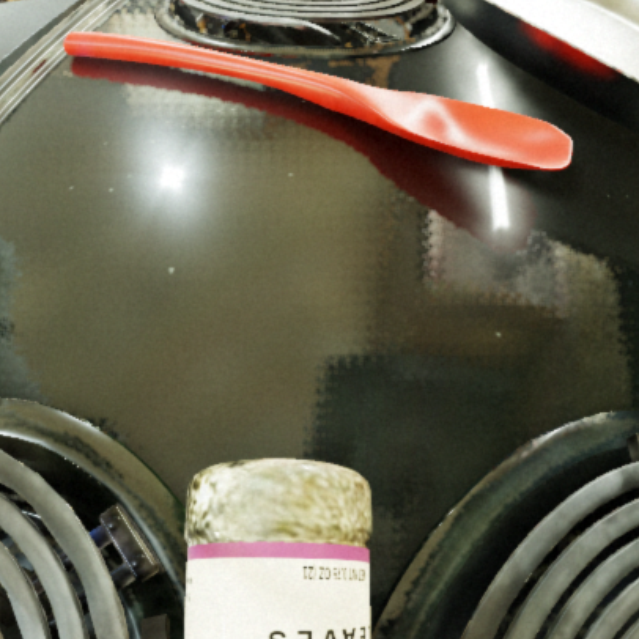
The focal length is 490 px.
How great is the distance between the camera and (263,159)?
0.711 feet

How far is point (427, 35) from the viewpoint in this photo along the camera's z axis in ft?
0.983

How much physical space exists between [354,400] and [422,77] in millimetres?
212

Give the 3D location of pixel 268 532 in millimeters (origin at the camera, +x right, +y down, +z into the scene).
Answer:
(-10, 42, 90)

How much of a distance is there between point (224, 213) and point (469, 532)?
0.149m

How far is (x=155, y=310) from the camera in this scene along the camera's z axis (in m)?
0.170

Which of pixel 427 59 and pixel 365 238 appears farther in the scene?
pixel 427 59

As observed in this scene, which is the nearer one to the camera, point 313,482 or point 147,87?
point 313,482

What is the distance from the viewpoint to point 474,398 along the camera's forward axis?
0.522 feet

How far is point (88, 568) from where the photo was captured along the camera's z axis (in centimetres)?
10.7

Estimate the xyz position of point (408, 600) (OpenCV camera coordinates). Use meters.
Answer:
(0.026, 0.077, 0.120)

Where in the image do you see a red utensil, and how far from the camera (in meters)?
(523, 140), 0.218 meters

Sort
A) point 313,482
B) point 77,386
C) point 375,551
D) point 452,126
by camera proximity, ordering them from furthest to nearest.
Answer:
point 452,126 > point 77,386 > point 375,551 > point 313,482

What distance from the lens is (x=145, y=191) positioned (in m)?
0.203

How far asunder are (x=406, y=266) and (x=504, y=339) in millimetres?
45

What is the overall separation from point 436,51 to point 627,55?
0.165 metres

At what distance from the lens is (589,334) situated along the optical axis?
17.8 cm

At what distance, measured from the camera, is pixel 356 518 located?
0.327ft
